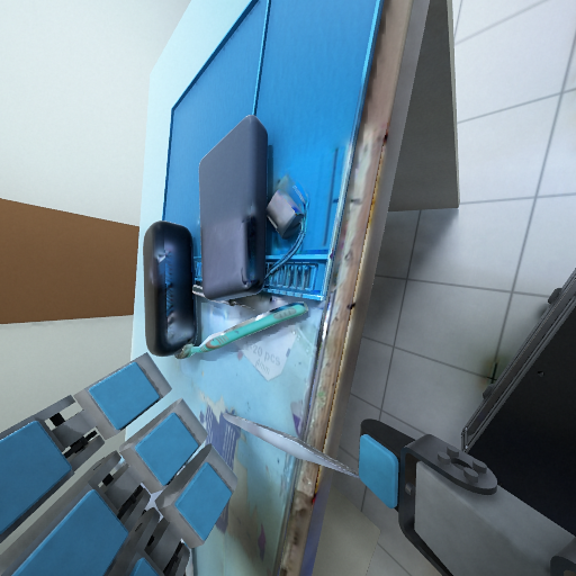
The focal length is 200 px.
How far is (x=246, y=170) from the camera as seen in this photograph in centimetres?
13.6

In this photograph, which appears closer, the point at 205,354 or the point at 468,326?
the point at 205,354

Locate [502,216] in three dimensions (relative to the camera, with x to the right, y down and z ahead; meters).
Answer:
(0.717, -0.239, 0.669)

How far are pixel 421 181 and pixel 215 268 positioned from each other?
69.9 centimetres

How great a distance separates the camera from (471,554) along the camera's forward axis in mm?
63

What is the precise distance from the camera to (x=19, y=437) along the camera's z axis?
0.065 m

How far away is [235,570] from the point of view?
0.582 feet

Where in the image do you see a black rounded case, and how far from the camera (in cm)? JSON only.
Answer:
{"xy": [168, 293], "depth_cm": 20.2}

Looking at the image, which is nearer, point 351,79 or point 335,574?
point 351,79

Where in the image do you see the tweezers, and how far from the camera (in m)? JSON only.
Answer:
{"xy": [258, 429], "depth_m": 0.154}

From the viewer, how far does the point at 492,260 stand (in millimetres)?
683

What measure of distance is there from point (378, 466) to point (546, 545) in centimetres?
4.7

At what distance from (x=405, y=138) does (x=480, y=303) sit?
2.050 ft

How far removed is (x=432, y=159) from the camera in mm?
484

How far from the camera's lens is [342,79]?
0.114 m

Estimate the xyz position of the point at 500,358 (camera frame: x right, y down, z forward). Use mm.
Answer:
(707, 235, 667)

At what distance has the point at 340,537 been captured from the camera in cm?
85.6

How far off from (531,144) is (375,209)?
971 millimetres

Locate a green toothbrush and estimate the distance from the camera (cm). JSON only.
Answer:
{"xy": [284, 311], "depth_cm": 13.2}

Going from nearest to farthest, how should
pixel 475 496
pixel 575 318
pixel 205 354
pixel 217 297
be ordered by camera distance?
pixel 475 496, pixel 217 297, pixel 205 354, pixel 575 318
